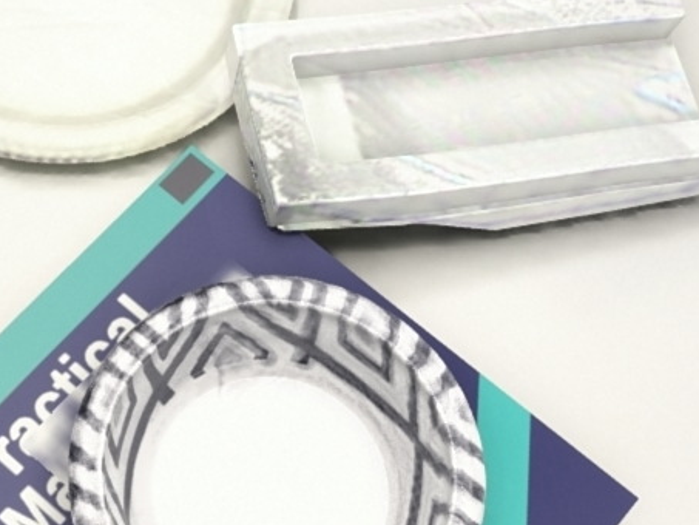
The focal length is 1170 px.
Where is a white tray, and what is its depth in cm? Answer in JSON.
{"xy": [334, 153], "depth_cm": 50.8}
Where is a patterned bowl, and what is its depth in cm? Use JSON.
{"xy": [250, 453], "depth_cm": 46.2}
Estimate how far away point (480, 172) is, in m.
0.497
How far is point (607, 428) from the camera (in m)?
0.525
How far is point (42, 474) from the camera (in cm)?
45.7
